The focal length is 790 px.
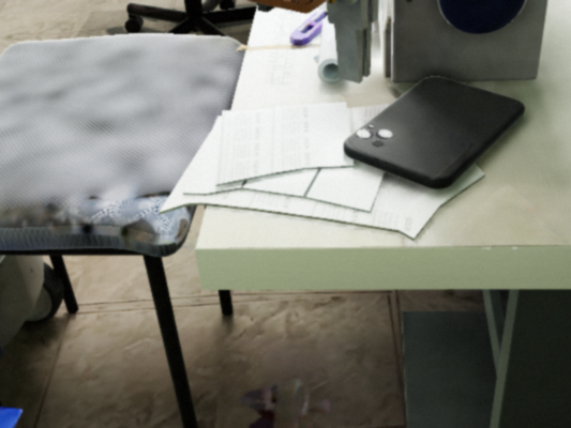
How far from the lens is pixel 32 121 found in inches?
43.71

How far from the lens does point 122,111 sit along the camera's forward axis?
3.674ft

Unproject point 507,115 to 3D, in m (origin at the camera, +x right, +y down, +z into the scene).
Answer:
(0.185, -0.083, 0.666)

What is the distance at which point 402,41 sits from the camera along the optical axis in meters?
0.711

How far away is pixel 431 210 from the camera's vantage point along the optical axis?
58.4 centimetres

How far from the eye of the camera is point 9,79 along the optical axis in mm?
1234

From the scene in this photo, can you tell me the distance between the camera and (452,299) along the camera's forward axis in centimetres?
161.5

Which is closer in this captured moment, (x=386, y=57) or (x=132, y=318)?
(x=386, y=57)

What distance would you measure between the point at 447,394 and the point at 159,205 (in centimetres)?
68.1

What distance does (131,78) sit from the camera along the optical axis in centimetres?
120.4

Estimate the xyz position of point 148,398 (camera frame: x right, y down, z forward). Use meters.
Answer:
(-0.254, 0.342, 1.461)

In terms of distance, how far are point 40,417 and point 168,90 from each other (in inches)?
26.77

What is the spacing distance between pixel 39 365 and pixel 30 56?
61.2 centimetres

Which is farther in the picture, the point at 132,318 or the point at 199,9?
the point at 199,9

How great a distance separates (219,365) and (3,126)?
0.641 m

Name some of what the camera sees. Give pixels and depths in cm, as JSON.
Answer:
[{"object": "white printed label sheets", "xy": [290, 146], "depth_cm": 65.7}, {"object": "purple thread snips", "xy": [315, 30], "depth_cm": 83.0}, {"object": "black phone", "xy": [438, 136], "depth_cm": 64.2}, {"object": "label sheet", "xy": [342, 188], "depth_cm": 60.9}]

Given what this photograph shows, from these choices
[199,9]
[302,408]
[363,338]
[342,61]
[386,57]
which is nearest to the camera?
[342,61]

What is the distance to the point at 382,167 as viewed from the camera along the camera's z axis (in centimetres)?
61.7
